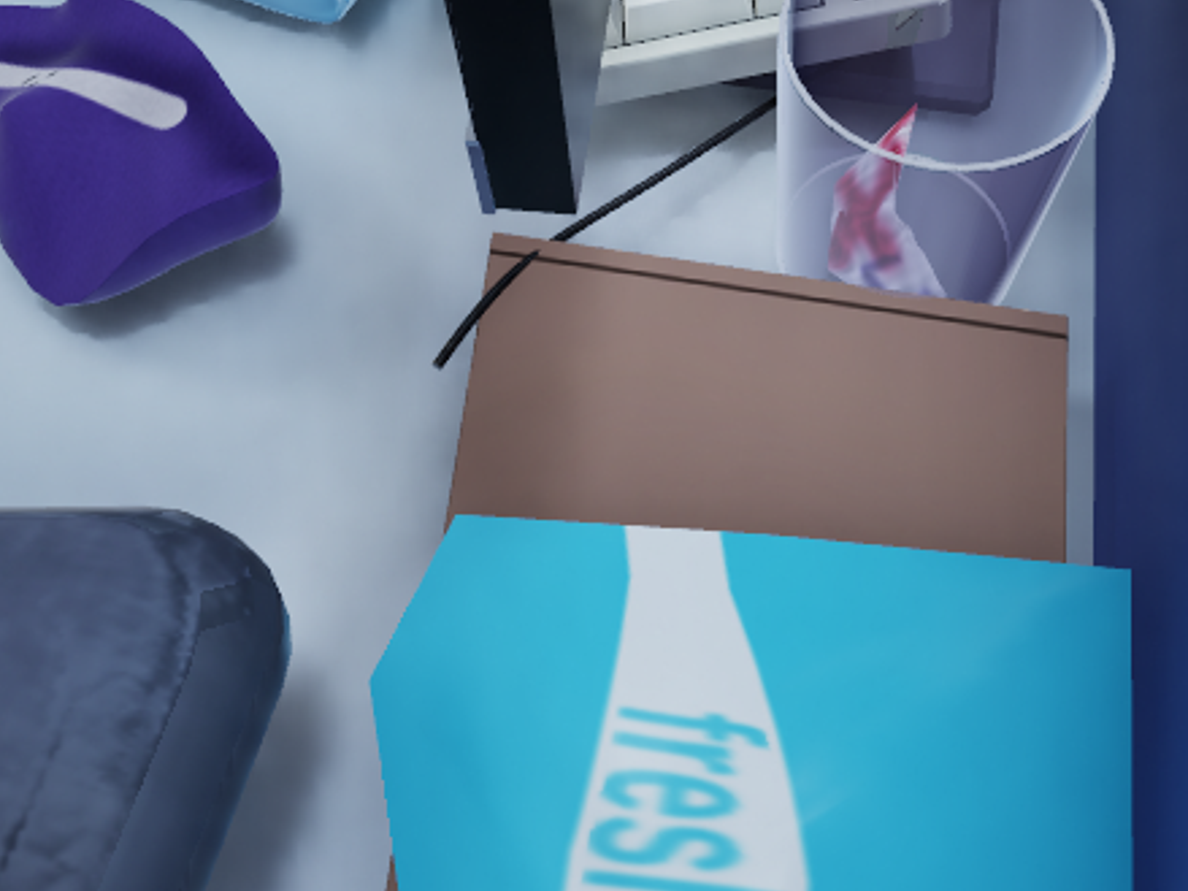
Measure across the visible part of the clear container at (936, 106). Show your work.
True span ≈ 7.4 cm
Edge pixels: (777, 93), (1092, 119)
Apparent span = √((1092 - 777)² + (119 - 93)²) = 316 px
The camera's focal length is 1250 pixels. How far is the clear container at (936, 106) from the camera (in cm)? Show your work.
Depth = focal length · true span / apparent span = 1250 · 7.4 / 316 = 29.3 cm
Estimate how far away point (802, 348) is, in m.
0.330
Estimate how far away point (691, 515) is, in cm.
31.0
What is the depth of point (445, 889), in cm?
25.0
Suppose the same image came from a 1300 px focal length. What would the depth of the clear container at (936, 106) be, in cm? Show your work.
Depth = focal length · true span / apparent span = 1300 · 7.4 / 316 = 30.4 cm
